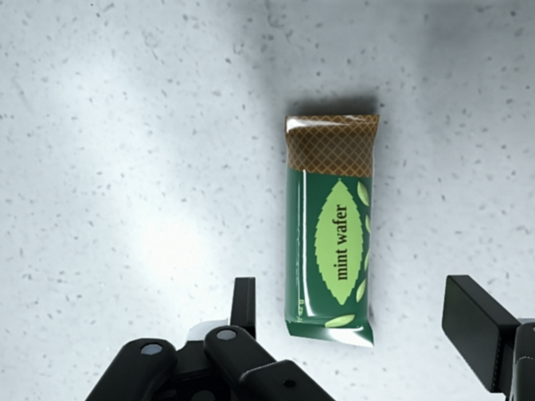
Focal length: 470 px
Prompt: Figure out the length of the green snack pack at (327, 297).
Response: 4.8 inches.

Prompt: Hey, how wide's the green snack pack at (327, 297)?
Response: 1.7 inches.

